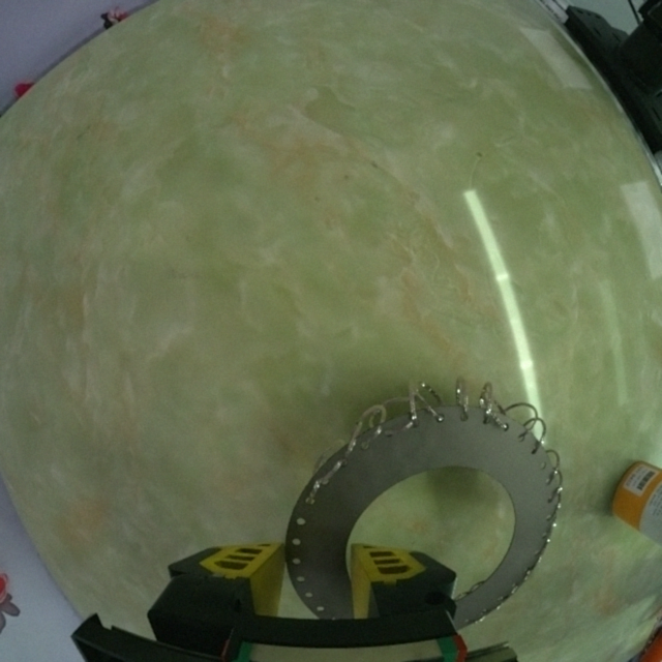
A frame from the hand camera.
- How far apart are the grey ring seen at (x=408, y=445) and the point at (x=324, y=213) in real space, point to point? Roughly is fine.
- I'd say 0.13 metres.
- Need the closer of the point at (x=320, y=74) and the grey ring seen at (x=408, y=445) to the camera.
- The grey ring seen at (x=408, y=445) is the nearer one.
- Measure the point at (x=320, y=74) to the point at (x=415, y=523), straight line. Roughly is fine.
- Looks like 0.31 metres.
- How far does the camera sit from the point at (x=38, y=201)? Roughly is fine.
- Around 0.19 metres.
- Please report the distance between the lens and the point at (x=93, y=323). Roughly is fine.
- The point at (x=93, y=323) sits about 0.18 metres away.
